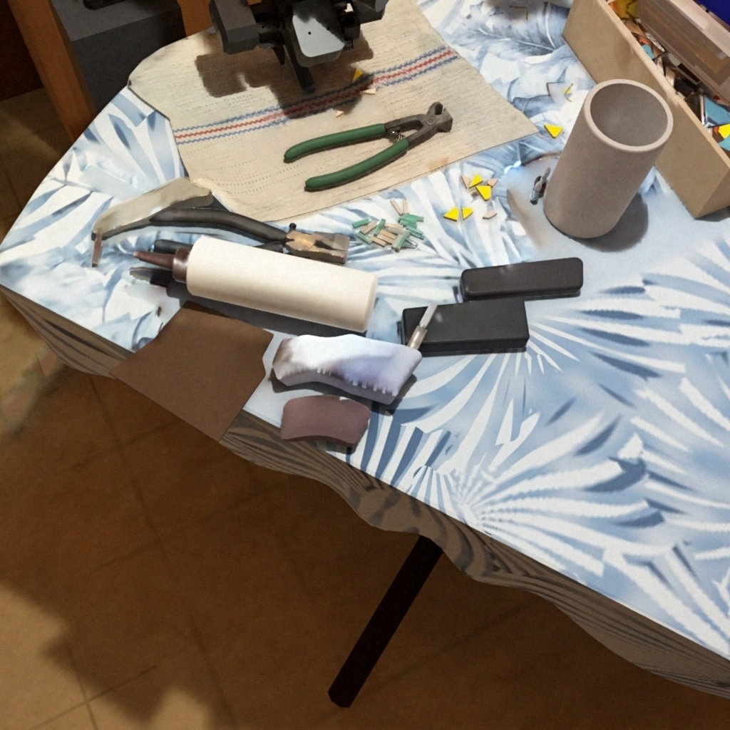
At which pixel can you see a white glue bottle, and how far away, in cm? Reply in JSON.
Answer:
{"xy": [294, 275], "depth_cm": 77.6}

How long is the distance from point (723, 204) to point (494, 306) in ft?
0.995

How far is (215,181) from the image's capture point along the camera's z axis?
0.865 metres

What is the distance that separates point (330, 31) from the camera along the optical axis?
0.836m

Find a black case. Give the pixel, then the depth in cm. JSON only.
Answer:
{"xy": [463, 319], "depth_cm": 80.7}

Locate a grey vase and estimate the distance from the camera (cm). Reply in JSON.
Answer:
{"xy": [640, 129], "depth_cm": 81.7}

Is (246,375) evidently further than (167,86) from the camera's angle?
No

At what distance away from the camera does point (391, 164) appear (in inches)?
35.85

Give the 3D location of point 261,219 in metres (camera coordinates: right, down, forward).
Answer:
(-0.112, -0.156, 0.870)

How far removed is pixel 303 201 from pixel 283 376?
0.221 meters

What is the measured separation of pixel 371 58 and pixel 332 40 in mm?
144

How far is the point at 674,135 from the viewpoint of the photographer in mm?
881

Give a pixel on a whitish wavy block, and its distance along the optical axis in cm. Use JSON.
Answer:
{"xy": [341, 367], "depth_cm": 76.4}

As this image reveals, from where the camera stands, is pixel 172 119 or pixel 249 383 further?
pixel 172 119

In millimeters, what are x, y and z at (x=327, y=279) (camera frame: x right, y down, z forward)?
(-36, -82, 775)

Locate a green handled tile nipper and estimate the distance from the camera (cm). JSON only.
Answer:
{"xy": [347, 173], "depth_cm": 88.3}

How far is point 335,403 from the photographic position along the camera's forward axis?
75.5cm

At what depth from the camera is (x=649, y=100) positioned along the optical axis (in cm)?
78.6

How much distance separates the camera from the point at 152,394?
0.778 metres

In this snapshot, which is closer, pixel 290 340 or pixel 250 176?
pixel 290 340

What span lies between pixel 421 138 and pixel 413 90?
80 mm

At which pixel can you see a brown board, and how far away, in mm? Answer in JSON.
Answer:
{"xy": [229, 366], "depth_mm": 794}

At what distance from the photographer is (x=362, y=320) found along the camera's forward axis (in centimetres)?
77.8
